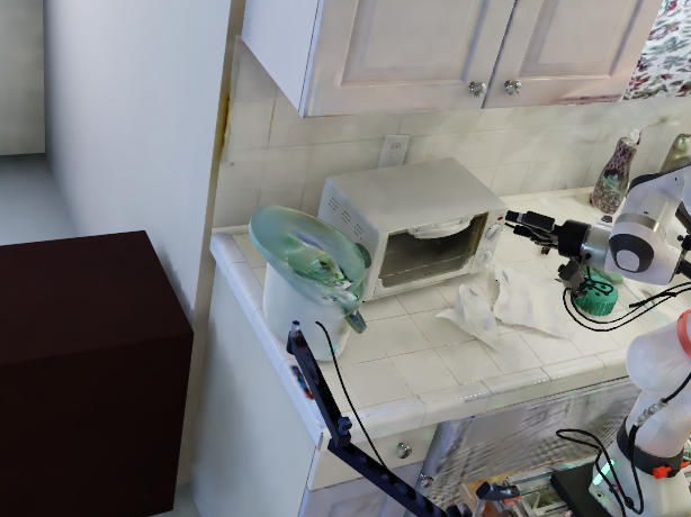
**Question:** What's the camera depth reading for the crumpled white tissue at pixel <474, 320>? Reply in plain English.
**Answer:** In camera coordinates, the crumpled white tissue at pixel <474, 320> has a depth of 1.96 m.

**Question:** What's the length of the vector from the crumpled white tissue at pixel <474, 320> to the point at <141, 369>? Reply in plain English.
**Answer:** The real-world distance between the crumpled white tissue at pixel <474, 320> and the point at <141, 369> is approximately 0.79 m.

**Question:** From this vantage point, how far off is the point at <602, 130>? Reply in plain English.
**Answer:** In this image, the depth of the point at <602, 130> is roughly 2.43 m.

